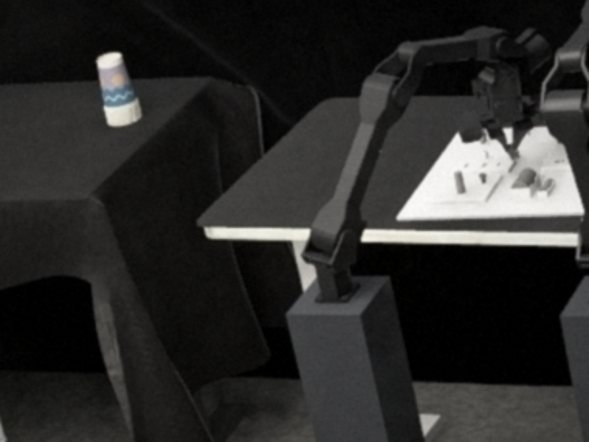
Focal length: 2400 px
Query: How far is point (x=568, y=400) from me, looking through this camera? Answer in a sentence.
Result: In this image, the depth of point (x=568, y=400) is roughly 17.3 feet.
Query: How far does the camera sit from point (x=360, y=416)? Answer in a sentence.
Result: Point (x=360, y=416) sits 13.7 feet from the camera.
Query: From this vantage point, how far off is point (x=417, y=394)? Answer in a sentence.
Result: Seen from the camera, point (x=417, y=394) lies at a depth of 17.9 feet.
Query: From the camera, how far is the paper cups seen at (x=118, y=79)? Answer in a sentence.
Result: The camera's distance to the paper cups seen at (x=118, y=79) comes out to 16.7 feet.
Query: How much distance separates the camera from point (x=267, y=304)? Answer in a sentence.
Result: The z-distance from the camera to point (x=267, y=304) is 17.6 feet.
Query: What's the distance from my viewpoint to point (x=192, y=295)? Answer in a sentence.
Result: The estimated depth of point (x=192, y=295) from the camera is 16.5 feet.
